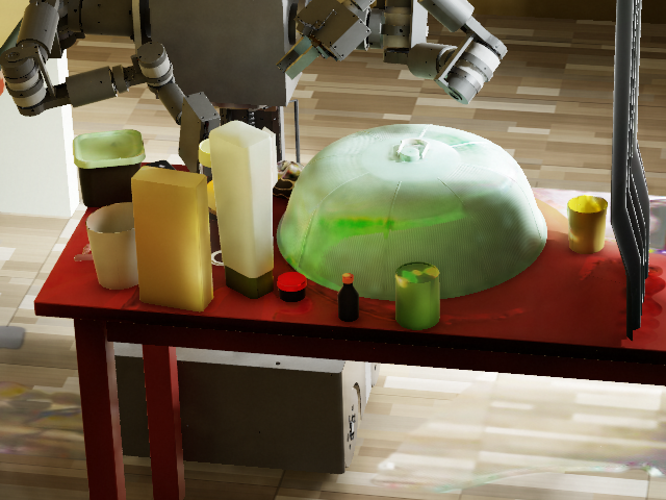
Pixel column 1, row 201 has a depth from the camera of 661 cm.
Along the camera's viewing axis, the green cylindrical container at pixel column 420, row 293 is 445 cm out.
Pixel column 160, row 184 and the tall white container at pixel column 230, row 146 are 15 cm apart.
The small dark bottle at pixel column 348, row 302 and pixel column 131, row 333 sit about 46 cm from each other.
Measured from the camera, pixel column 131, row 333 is 467 cm away.
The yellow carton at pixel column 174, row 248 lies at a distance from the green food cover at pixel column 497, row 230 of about 62 cm.
